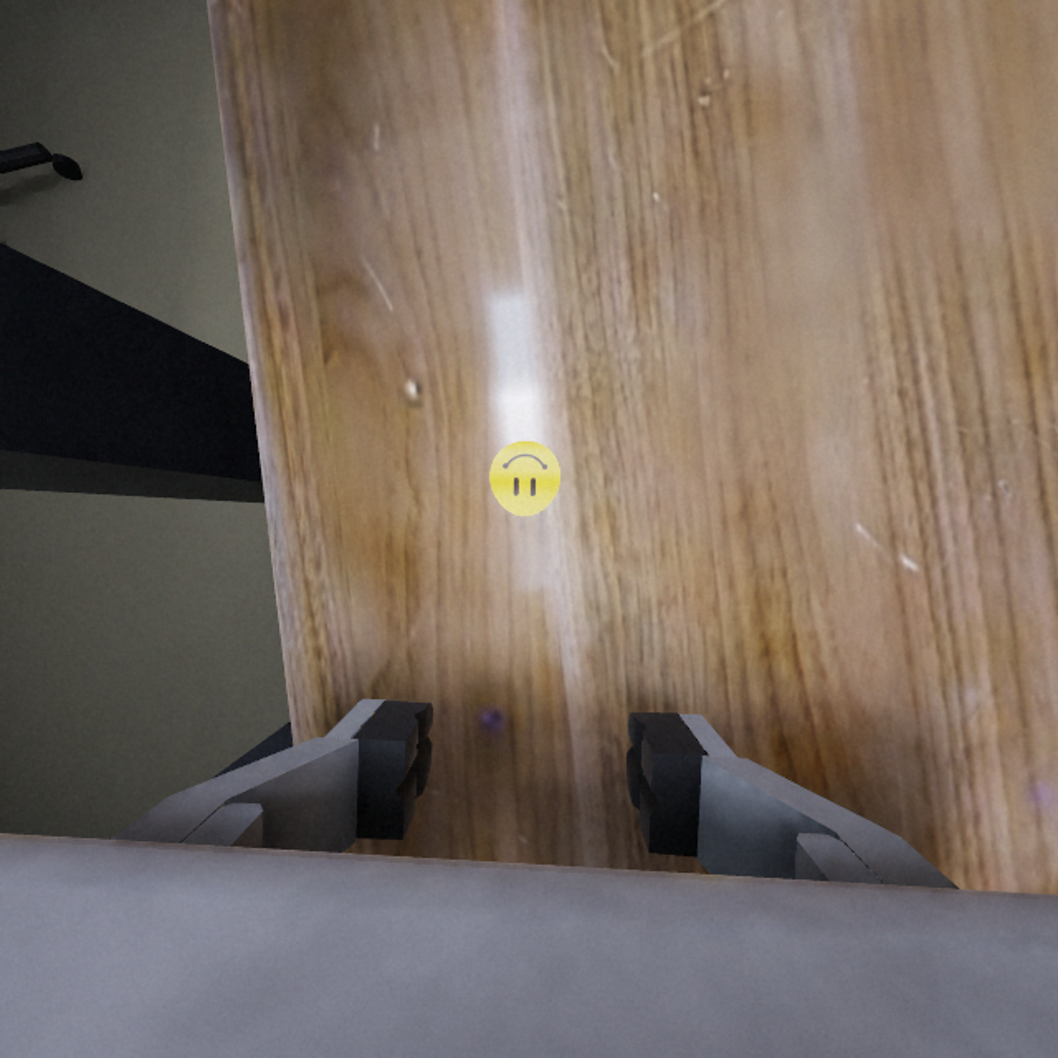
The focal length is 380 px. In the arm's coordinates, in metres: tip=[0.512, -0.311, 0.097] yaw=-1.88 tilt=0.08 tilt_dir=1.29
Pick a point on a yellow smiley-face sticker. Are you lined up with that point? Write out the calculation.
Yellow smiley-face sticker: pixel (534, 485)
Spot straight below the gripper: (543, 653)
Gap right in the picture ≈ -0.006 m
Gap up in the picture ≈ 0.060 m
Picture right, in the arm's axes = (cos(yaw), sin(yaw)) = (cos(-1.88), sin(-1.88)) = (-0.304, -0.953)
Picture up, in the arm's axes = (-sin(yaw), cos(yaw)) = (0.953, -0.304)
Move = gap right × picture right + gap up × picture up = -0.006 × (-0.304, -0.953) + 0.060 × (0.953, -0.304) = (0.059, -0.013) m
Target = tip + move = (0.512, -0.311) + (0.059, -0.013) = (0.571, -0.324) m
Length of the move = √(0.059² + (-0.013)²) = 0.060 m
Lined up (within 0.02 m)? 0.060 ≥ 0.02, so no
